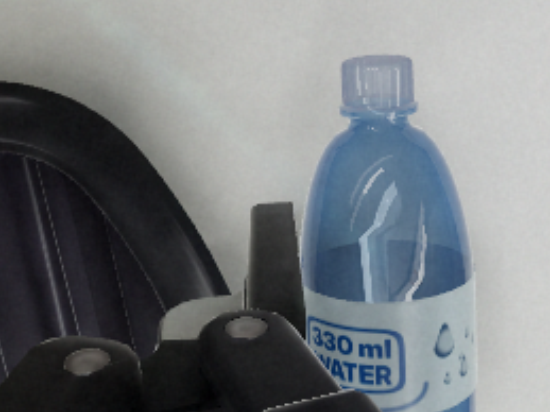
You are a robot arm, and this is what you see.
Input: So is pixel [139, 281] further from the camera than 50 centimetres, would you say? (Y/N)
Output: N
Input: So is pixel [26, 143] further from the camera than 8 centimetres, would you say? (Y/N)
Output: Y
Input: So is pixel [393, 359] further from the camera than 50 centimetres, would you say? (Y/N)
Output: N
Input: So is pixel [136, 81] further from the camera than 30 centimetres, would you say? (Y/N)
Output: N
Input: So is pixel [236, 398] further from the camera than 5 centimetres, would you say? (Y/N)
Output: Y
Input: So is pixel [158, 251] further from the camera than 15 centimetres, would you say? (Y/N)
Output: Y
